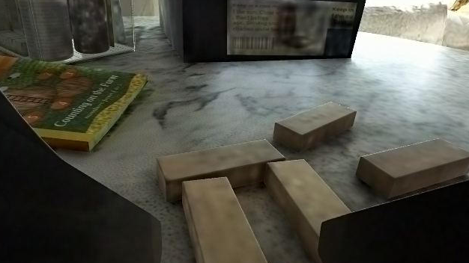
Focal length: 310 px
After a 10 centimetres push forward along its pointing axis, is the end effector still shy of the condiment caddy at pixel (47,22)? Write 1 for yes and 0 for no.
Answer: 1
aim check on the black box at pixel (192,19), tolerance 3 centimetres
Write 1 for yes and 0 for no.
Answer: 0
by how far is the condiment caddy at pixel (47,22) above or below the gripper axis in the wrist cam image
Measure in centimeters.
Answer: up 5.8 centimetres
Hey, is the hand aimed at the wooden block at pixel (217,209) to within about 5 centimetres? Write 1 for yes and 0 for no.
Answer: 1
What left-right shift would put the TCP in line with the condiment caddy at pixel (47,22)? Measure in centimeters.
Answer: left 19.4 centimetres
